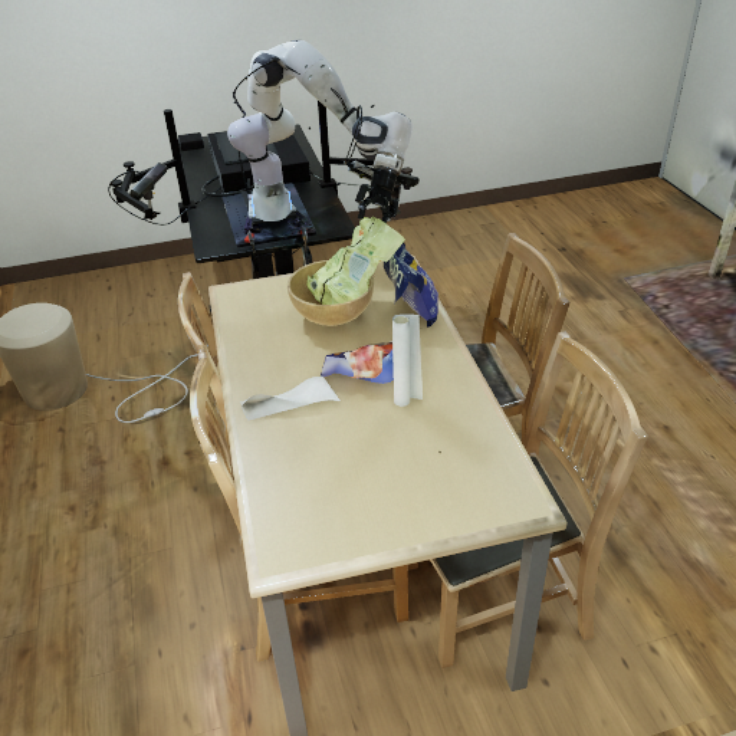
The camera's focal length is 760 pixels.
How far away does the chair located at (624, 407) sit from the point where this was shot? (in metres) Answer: ~1.96 metres
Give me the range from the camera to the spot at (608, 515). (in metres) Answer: ~2.04 metres
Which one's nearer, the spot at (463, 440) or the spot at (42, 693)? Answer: the spot at (463, 440)
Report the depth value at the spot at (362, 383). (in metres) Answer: ~2.23 metres
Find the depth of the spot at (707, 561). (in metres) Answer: ~2.64 metres
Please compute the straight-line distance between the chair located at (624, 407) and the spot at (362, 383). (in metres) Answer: ~0.73 metres
